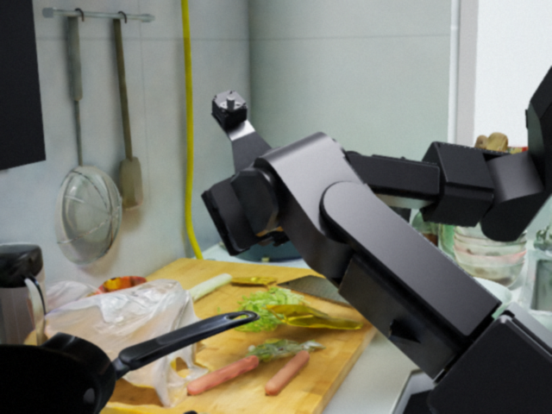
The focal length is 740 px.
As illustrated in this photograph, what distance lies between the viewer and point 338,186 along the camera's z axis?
56.2 cm

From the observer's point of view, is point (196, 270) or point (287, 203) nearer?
point (287, 203)

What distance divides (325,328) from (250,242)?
0.582 metres

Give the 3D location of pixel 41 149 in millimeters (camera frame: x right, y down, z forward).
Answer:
(-203, -50, 645)

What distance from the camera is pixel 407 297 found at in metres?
0.530

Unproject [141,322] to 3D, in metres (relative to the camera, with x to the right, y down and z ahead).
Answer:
(-0.190, 0.163, 1.052)

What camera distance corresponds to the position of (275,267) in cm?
156.2

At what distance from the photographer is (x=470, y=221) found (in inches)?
42.95

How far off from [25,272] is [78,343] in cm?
28.5

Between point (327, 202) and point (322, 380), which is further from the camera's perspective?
point (322, 380)

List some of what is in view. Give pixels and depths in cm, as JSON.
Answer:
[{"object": "hanging spatula", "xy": [133, 171], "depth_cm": 142.4}, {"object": "pink sausage", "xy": [285, 374], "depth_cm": 101.4}, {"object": "stacked bowl", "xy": [461, 257], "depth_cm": 146.1}, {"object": "black pan", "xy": [63, 360], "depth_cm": 82.3}, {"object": "strainer", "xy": [89, 218], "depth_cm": 126.8}, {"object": "yellow hose", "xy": [189, 154], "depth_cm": 164.7}]

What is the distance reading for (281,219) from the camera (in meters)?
0.610

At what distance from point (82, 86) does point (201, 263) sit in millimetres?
499

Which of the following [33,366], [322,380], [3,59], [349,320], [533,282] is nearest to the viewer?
[3,59]

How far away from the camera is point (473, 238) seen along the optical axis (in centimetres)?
142.3

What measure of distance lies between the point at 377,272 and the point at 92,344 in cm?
40.2

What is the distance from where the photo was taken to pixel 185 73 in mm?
1613

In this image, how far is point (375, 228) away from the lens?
54.7 centimetres
